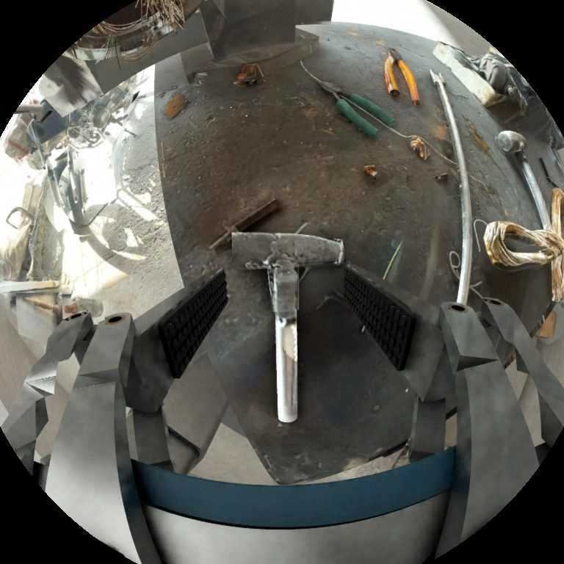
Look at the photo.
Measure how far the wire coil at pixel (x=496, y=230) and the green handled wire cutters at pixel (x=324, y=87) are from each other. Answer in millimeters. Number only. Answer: 291
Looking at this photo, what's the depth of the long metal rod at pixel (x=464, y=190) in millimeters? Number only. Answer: 193
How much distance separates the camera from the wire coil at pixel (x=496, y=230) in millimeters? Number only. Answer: 169
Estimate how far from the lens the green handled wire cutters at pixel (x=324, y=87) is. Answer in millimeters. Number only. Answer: 210
